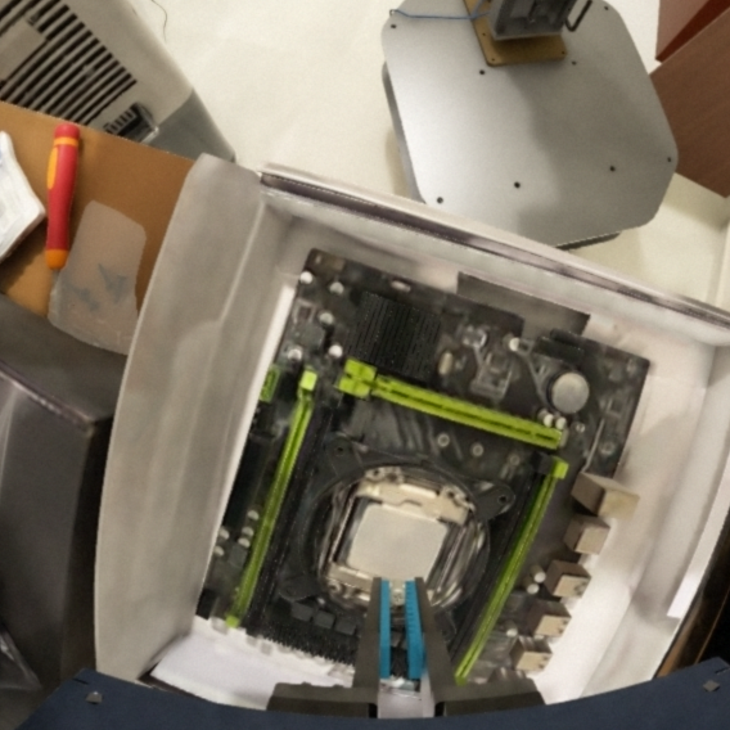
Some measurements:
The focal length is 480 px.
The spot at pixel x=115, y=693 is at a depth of nine centimetres.
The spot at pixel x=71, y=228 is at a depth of twenty-six centimetres.
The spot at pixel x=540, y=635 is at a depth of twenty-two centimetres.
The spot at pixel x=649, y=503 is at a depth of twenty-three centimetres.
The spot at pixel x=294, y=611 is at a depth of twenty-three centimetres.
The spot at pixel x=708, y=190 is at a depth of one hundred eleven centimetres.
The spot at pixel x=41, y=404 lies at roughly fifteen centimetres from the camera.
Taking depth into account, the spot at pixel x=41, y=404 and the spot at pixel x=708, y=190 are one hundred fifty-eight centimetres apart.
